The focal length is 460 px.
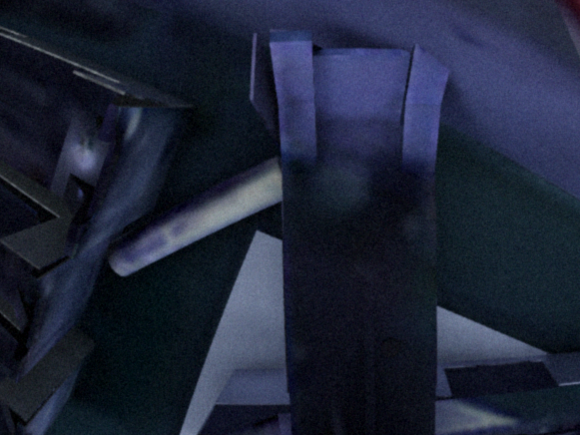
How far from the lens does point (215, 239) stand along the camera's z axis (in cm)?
18.1

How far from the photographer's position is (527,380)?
151 millimetres

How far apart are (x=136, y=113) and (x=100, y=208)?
0.03 m

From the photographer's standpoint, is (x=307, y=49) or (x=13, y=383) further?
(x=13, y=383)

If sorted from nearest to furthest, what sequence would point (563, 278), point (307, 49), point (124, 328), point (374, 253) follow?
point (307, 49) → point (374, 253) → point (563, 278) → point (124, 328)

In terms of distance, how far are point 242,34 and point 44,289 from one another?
10.8 centimetres

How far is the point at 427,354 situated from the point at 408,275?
24mm

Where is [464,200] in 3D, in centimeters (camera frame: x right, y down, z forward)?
(6.5, -0.8, 16.4)

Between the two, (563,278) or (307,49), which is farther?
(563,278)

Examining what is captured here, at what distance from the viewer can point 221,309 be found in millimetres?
187

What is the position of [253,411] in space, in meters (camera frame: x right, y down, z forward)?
(-0.015, 0.069, 0.155)

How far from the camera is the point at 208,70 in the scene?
169 millimetres

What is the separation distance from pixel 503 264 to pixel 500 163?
41 mm

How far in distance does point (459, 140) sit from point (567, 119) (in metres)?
0.07

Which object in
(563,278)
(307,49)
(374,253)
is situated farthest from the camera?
(563,278)

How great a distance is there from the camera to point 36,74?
0.15 m

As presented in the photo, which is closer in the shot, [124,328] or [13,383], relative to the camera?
[13,383]

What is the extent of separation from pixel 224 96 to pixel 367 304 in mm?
96

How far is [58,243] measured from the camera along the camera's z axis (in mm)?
140

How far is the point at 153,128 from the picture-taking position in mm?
138

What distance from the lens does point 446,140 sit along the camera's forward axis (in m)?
0.16

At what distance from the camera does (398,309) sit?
0.12 meters

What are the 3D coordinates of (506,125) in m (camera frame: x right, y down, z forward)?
(0.062, -0.029, 0.123)
